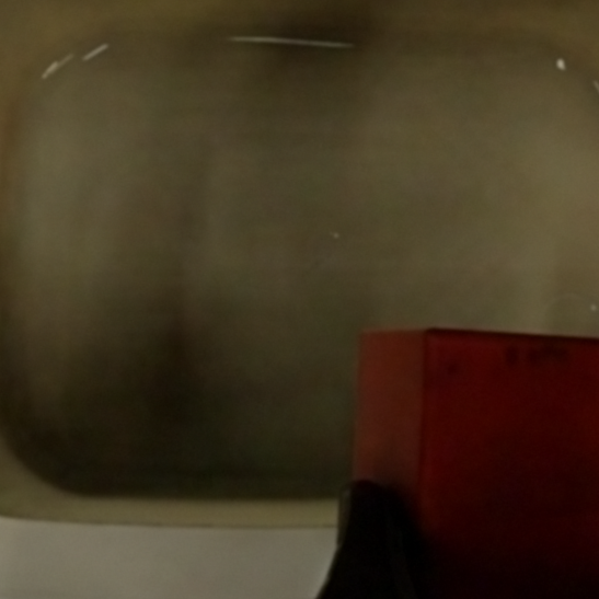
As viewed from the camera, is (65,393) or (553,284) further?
(553,284)

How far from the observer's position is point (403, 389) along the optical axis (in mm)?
107

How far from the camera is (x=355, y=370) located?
303mm

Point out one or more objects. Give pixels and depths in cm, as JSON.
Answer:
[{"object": "red block", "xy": [573, 428], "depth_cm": 9.8}]

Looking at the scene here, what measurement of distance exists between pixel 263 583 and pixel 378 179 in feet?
0.69

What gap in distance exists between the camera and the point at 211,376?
11.74 inches

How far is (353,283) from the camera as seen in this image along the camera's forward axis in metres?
0.31

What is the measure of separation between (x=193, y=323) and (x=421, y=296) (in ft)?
0.33

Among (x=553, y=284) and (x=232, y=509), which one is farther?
(x=553, y=284)

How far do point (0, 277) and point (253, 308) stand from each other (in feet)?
0.37

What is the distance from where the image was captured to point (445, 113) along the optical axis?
1.095 ft

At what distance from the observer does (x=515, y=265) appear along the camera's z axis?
319 mm

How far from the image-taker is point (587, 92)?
34.4cm

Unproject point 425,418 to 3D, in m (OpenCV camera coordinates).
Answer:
(0.017, 0.016, 0.096)

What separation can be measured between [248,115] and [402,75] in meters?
0.08

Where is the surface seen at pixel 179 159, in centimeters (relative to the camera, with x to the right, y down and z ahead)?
(-5.5, -6.5, 31.9)

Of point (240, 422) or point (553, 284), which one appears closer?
point (240, 422)

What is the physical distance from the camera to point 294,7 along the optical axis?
12.54 inches
